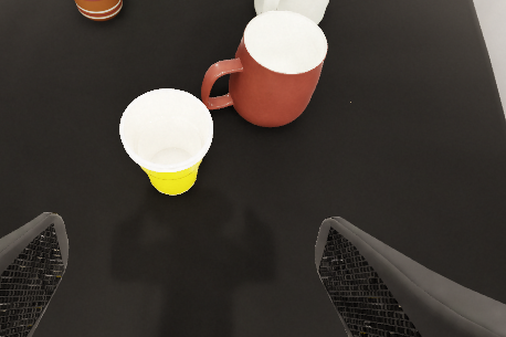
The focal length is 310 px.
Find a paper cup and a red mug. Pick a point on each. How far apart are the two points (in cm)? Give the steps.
Paper cup: at (162, 138), depth ~ 31.0 cm
Red mug: at (293, 60), depth ~ 35.1 cm
Difference across the image ~ 17.2 cm
Depth difference = 35.1 - 31.0 = 4.1 cm
Straight-line distance = sqrt(difference across the image**2 + depth difference**2) = sqrt(17.2**2 + 4.1**2) = 17.7 cm
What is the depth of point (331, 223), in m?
0.109
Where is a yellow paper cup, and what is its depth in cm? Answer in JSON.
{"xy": [187, 172], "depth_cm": 26.4}
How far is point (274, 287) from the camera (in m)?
0.293
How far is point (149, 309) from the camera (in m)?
0.280
